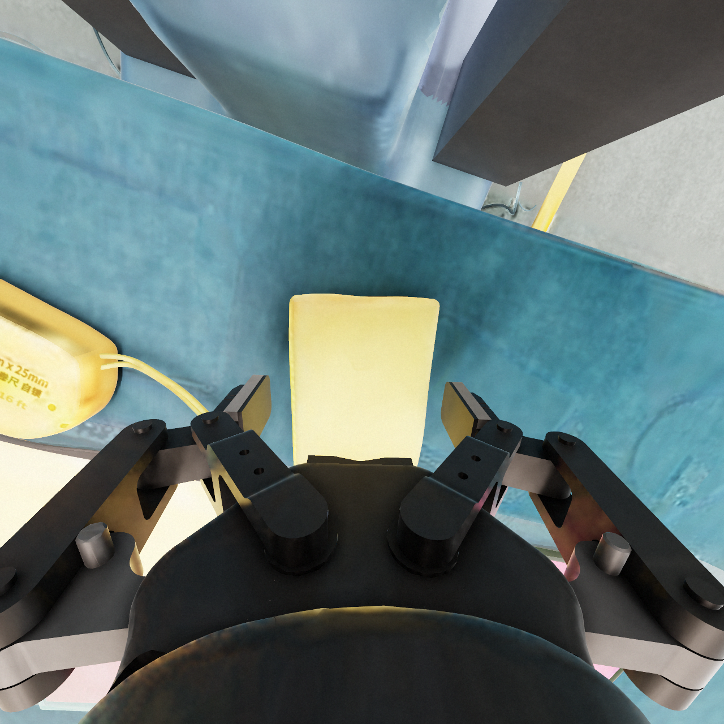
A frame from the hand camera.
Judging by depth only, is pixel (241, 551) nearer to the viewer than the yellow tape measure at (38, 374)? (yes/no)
yes
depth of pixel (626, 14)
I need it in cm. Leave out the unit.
18.3
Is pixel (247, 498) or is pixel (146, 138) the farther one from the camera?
pixel (146, 138)
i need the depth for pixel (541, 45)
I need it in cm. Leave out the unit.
22.2
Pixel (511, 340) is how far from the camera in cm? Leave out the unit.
17.3
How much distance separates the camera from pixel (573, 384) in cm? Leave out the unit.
18.4
